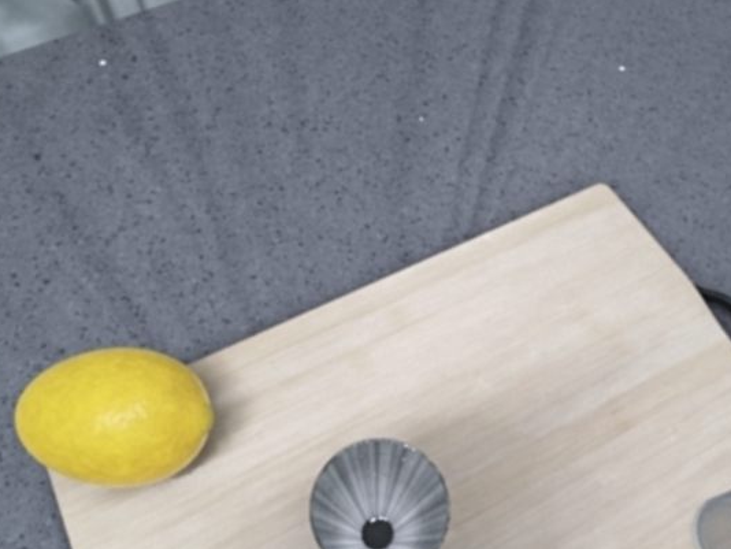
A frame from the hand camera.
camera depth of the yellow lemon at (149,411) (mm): 260
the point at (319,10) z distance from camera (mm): 536
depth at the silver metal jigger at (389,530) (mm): 235
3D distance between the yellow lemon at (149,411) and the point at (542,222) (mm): 264
